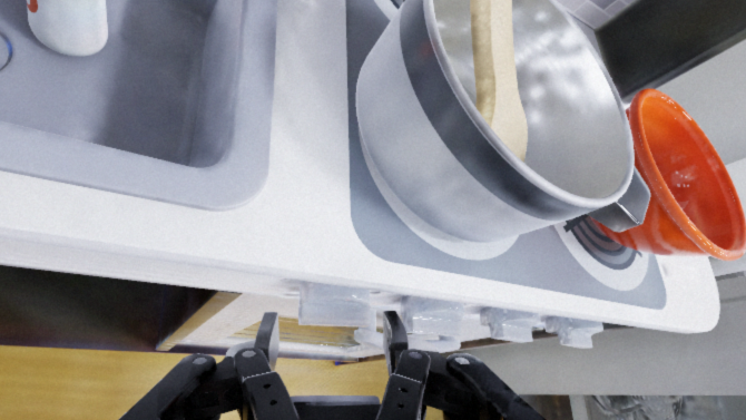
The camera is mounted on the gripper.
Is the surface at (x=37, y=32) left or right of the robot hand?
left
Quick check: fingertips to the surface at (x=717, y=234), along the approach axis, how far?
5.4 centimetres
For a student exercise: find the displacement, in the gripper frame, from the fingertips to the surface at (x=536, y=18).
right 10.6 centimetres, then up 15.5 centimetres, then forward 3.9 centimetres
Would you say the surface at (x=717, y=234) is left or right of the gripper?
right
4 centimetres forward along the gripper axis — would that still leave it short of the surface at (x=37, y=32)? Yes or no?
no
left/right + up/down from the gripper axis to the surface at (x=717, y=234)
right 24.3 centimetres, then up 3.6 centimetres
